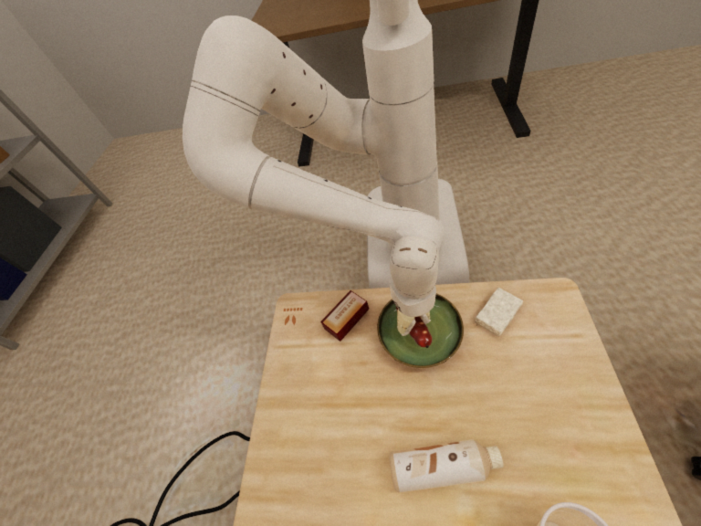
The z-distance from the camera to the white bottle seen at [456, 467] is 603 millimetres.
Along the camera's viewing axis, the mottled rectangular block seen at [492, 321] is 792 millimetres out.
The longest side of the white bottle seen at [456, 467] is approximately 182 millimetres.
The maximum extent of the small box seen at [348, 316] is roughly 123 millimetres.
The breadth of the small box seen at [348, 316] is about 72 millimetres.
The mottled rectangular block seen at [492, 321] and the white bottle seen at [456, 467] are 329 millimetres apart.
